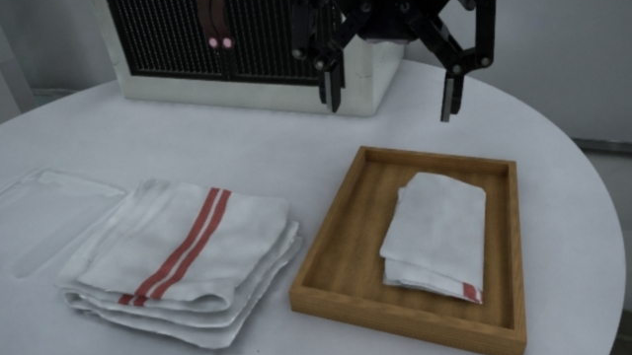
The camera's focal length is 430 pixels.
Prompt: Calculate the distance from the folded white cloth at pixel (449, 235) to the surface at (363, 246). Reply in plain English.
Response: It's about 81 mm.

Prompt: camera distance: the wooden tray wall at pixel (307, 277) less than the surface at (396, 84)?
Response: Yes.

Prompt: Is the surface at (488, 65) further back in the scene than the folded white cloth at pixel (449, 235)?
Response: No.

Prompt: the depth at the surface at (622, 267)? Reply in plain English.
Response: About 375 mm from the camera.

Prompt: What's the range from the camera to the surface at (494, 93)? Reply in plain English.
Response: 690 mm, roughly.

